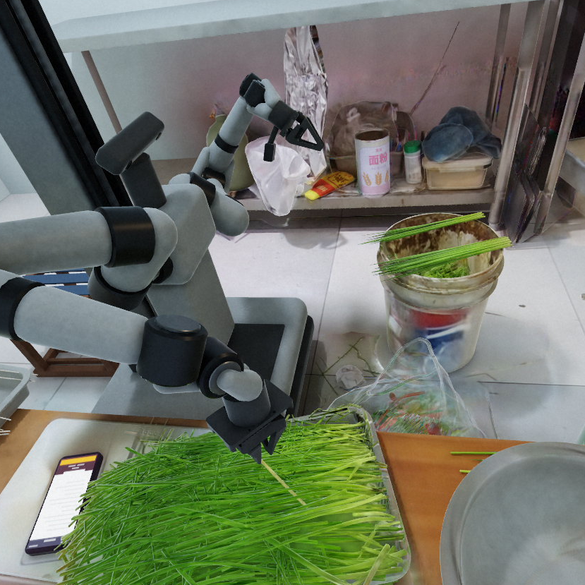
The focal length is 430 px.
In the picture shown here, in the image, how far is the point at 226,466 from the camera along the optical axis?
2.126ft

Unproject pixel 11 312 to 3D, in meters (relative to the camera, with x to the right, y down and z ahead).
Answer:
(-0.272, 0.020, 0.431)

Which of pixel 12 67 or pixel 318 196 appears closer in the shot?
pixel 12 67

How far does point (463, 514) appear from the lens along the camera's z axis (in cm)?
52.8

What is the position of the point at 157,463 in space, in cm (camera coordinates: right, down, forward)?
(-21.6, 27.7, 69.3)

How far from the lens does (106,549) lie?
58.9 cm

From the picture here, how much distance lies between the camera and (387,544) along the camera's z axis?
1.802 feet

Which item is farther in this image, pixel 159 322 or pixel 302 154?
pixel 302 154

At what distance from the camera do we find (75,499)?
2.361 ft

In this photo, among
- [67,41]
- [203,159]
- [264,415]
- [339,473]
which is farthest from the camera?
[67,41]

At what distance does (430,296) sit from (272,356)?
410 mm

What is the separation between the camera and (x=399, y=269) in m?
0.989

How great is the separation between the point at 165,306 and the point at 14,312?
0.470m

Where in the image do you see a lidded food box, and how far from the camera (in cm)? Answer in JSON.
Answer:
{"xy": [468, 178], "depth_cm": 156.0}

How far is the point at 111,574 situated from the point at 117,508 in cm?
8.2

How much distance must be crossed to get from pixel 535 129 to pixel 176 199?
1394mm

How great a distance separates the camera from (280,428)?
22.36 inches

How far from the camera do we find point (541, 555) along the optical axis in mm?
554
